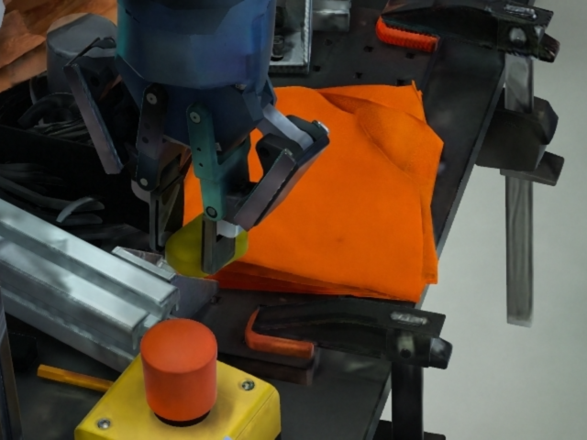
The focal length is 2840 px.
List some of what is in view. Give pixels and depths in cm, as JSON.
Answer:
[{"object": "clamp", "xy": [381, 332], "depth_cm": 147.4}, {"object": "pencil", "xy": [96, 383], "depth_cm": 149.1}, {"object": "black cables", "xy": [2, 180], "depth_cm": 155.5}]

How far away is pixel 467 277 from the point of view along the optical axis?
2642 millimetres

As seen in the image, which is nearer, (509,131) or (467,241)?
(509,131)

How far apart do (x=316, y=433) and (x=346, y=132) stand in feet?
0.68

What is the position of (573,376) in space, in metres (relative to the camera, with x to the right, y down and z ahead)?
(0.251, 0.140, 2.546)

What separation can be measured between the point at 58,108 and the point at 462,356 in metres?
1.04

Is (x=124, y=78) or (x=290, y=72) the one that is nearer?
(x=124, y=78)

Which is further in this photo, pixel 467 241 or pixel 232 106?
pixel 467 241

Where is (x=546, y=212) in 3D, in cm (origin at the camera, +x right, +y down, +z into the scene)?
(24.1, -0.7, 270.7)

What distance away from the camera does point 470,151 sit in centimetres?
163.1

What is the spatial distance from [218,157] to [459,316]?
49.31 inches

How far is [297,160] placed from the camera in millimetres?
1333

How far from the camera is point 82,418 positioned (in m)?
1.48

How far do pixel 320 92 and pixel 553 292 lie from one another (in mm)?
1027

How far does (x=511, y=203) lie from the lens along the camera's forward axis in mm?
1748

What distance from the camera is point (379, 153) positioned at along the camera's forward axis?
159.3 centimetres

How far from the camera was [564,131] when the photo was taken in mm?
2793

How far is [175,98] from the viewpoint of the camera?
135.7 centimetres
